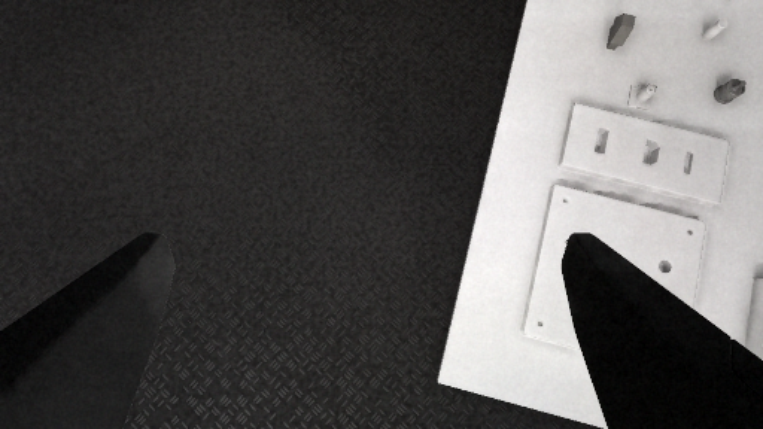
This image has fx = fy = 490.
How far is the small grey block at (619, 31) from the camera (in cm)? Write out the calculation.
Physical span ≈ 2.7 cm
Opposite edges: (611, 48), (628, 15)
Span in pixels = √((628 − 611)² + (48 − 15)²) = 37 px
Depth = focal length × physical span ÷ span in pixels = 490 × 2.7 ÷ 37 = 35.8 cm
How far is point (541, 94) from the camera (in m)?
0.374
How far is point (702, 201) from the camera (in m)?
0.355
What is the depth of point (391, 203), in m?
0.366
